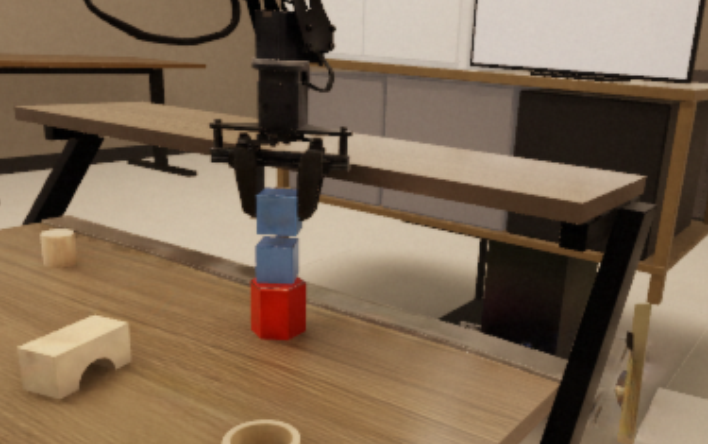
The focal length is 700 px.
> Less than 1100 millimeters from the camera: is that where the blue cube at x=276, y=218 is? Yes or no?
Yes
> The spot at pixel x=6, y=308 or the wooden bridge block at x=104, y=342: which one is nearer the camera?
The wooden bridge block at x=104, y=342
> Estimate the distance from the camera to the spot at pixel x=416, y=382.
474 millimeters
> Say how far the blue cube at x=276, y=218 is from the wooden bridge block at x=104, y=342.
143 millimeters
